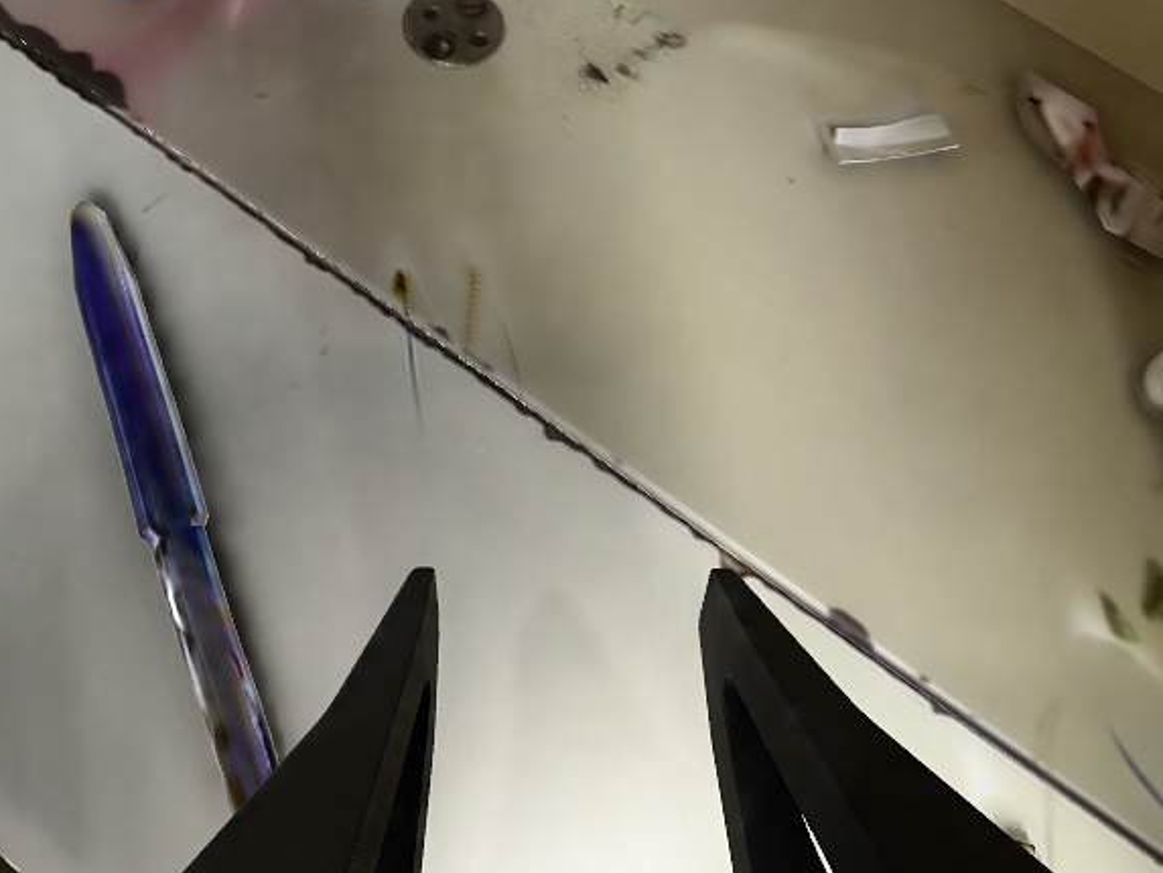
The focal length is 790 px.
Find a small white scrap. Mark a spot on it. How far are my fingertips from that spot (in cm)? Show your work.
Where the fingertips would meet: pixel (570, 592), depth ≈ 12.1 cm
Small white scrap: pixel (881, 143), depth ≈ 19.3 cm
Ahead = object depth - fingertip depth = 19.3 - 12.1 = 7.2 cm
Right of the fingertips ≈ 8.1 cm
Down from the fingertips ≈ -9.5 cm
Distance = √(ahead² + right² + down²) = √(7.2² + 8.1² + (-9.5)²) = 14.4 cm
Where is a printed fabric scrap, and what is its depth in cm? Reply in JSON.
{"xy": [1135, 210], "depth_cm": 18.7}
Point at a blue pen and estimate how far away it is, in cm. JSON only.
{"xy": [118, 352], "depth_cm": 15.4}
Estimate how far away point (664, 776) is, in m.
0.149
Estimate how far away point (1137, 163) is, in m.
0.201
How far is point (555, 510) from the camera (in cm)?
16.3
